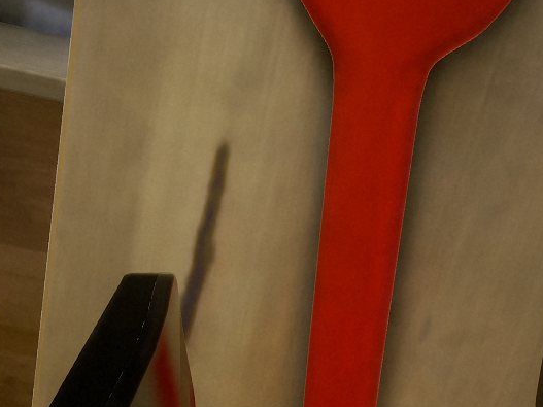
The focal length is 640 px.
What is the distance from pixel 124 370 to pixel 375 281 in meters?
0.115

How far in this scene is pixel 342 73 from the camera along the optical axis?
14.8cm

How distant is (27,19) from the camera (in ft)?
1.116

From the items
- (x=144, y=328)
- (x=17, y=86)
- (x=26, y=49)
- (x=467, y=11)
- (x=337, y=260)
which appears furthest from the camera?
(x=26, y=49)

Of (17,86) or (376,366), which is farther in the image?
(17,86)

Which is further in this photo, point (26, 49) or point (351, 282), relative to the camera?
point (26, 49)

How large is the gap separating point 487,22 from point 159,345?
115 mm

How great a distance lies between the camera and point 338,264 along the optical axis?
0.162m

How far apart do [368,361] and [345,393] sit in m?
0.011

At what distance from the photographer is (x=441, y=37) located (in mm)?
142

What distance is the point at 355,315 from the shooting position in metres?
0.165

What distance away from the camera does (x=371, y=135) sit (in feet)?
0.492

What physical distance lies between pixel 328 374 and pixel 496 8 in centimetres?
10.1

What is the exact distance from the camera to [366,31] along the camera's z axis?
5.62 inches

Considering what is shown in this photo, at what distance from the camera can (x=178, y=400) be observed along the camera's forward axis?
0.070 meters

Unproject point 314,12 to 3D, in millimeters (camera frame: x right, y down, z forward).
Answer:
(10, -43, 145)

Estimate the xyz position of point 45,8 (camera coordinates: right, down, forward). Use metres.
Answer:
(-0.118, -0.102, 0.338)
